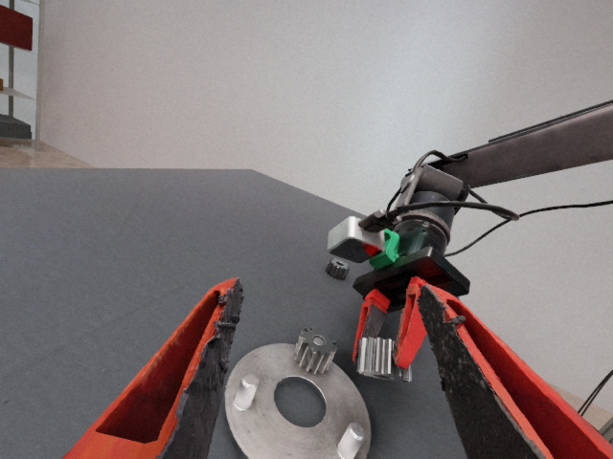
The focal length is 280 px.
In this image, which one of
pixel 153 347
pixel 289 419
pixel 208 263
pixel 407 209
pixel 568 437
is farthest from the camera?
pixel 208 263

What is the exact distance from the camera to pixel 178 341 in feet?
0.232

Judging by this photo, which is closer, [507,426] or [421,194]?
[507,426]

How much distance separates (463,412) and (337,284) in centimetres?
45.4

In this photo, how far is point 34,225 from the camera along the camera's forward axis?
0.379 meters

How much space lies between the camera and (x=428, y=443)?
26.9 centimetres

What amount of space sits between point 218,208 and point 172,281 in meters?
0.339

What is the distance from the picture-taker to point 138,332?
27.6 centimetres

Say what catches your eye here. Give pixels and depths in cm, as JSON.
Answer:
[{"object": "silver carrier plate", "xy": [255, 426], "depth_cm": 22.1}, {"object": "metal gear", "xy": [343, 270], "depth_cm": 53.4}]

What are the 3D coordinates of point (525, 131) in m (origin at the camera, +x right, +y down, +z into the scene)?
(0.359, -0.161, 0.458)

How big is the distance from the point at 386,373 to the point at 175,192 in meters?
0.642

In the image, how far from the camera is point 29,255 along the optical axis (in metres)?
0.323

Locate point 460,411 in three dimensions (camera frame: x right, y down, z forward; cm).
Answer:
(3.8, 4.5, 6.8)

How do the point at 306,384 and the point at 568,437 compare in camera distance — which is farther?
the point at 306,384

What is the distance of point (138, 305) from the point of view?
1.011 feet

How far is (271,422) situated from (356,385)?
11.5 cm

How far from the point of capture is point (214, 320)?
0.073m

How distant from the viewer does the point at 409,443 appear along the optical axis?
0.262 m
